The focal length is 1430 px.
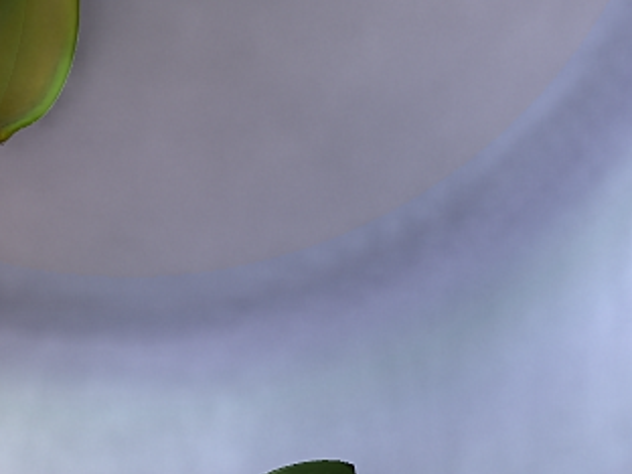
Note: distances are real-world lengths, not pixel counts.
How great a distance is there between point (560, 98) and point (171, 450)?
0.067 meters

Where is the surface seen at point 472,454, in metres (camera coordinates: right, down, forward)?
(0.020, 0.028, 0.184)

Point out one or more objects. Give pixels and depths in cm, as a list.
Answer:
- single green pod (35, 19): 16.1 cm

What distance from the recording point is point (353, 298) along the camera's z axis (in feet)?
0.617

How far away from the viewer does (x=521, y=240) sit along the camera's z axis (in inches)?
7.28

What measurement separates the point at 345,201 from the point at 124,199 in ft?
0.093

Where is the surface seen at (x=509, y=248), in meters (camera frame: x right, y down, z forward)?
(0.025, 0.001, 0.185)

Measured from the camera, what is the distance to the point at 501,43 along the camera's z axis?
175mm

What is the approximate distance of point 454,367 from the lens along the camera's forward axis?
0.186 metres

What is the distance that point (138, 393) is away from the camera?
0.610 feet

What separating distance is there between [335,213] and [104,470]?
0.044m

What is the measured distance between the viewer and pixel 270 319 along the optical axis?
18.8 cm

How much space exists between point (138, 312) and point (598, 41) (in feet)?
0.223

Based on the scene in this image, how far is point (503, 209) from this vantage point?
185mm

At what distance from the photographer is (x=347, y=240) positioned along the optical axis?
0.610 feet
